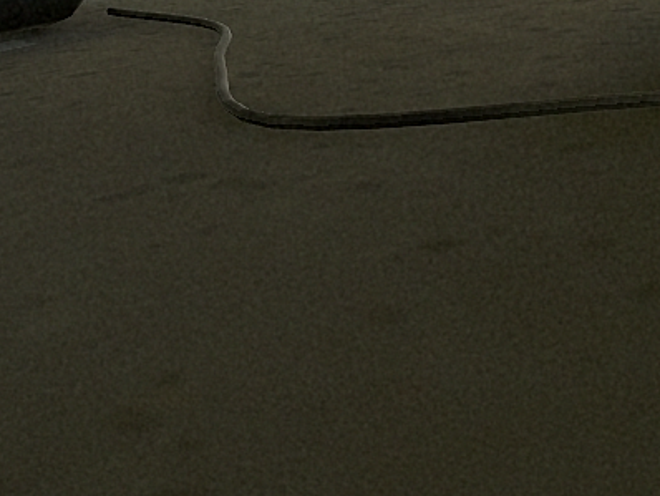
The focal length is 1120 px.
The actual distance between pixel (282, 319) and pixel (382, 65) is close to 18.7 cm.
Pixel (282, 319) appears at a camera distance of 17.2 cm.
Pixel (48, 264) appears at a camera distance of 20.6 cm.
